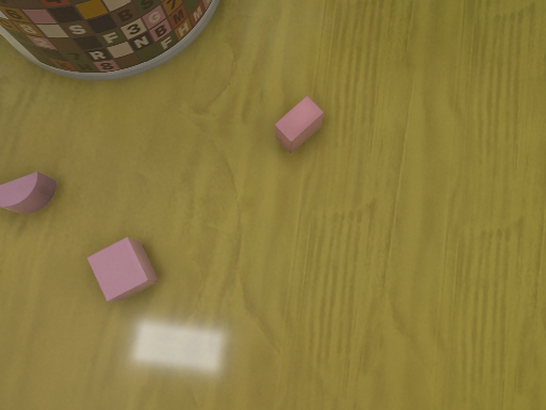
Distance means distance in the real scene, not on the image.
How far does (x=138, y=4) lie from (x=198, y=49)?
7.5 centimetres

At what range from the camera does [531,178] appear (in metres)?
0.35

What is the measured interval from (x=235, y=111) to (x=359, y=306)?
152mm

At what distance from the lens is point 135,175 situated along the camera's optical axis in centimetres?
35.5

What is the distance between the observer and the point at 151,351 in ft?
1.10

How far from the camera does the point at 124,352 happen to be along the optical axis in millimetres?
337

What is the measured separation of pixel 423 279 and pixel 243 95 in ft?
0.55

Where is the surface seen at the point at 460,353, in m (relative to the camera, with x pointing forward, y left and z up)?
(0.332, -0.116, -0.092)

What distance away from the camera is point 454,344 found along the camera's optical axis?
33.3 centimetres

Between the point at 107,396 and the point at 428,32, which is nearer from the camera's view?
the point at 107,396

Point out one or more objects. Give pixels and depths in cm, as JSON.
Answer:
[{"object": "pink half circle block", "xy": [32, 192], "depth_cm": 32.7}, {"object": "small pink block", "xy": [293, 120], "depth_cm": 32.9}, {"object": "pink cube", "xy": [126, 264], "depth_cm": 31.7}]

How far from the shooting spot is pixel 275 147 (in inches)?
14.02

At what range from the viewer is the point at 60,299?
34.3 cm

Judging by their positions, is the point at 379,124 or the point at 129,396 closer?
the point at 129,396

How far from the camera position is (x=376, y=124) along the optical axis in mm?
357

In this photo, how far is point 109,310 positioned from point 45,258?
54 mm

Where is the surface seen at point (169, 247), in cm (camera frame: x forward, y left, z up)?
(34.7, 6.7, -2.7)
